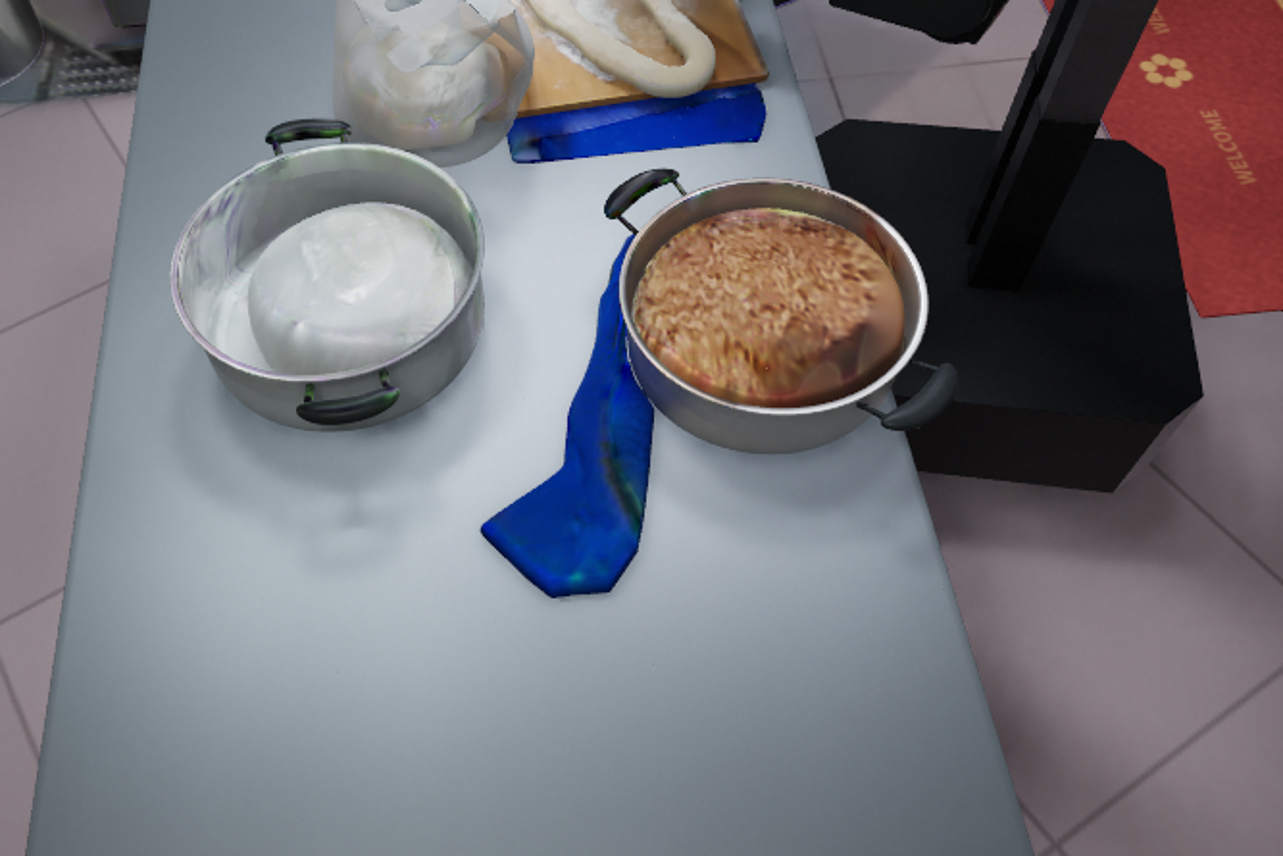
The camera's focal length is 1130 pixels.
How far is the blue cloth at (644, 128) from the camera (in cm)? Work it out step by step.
Actual size ≈ 29.7 cm
Endpoints: (510, 147), (765, 111)
Apparent size = √((765 − 510)² + (147 − 111)²) = 258 px
Depth = focal length × actual size ÷ apparent size = 1130 × 29.7 ÷ 258 = 130.1 cm
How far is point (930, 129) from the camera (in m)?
2.04
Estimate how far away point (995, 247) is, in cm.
176.2
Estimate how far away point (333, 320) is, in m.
1.09
